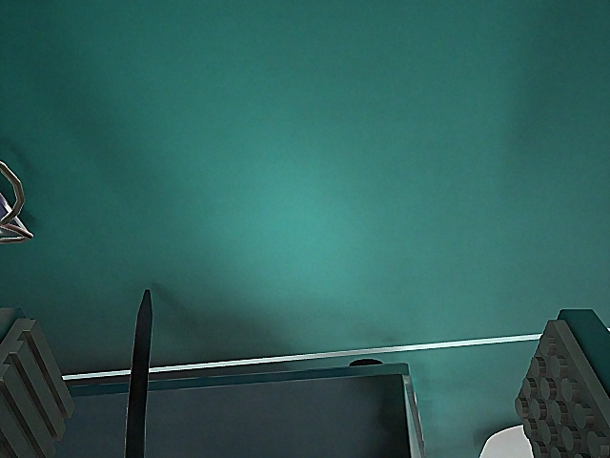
the spot at pixel (537, 380) → the spot at pixel (330, 385) length (cm)	10
the spot at pixel (303, 400)–the spot at pixel (557, 327) distance (cm)	12
distance from the spot at pixel (352, 378) to the spot at pixel (182, 431) (cm)	6
sensor-to-spot at pixel (303, 400) distance (cm)	17
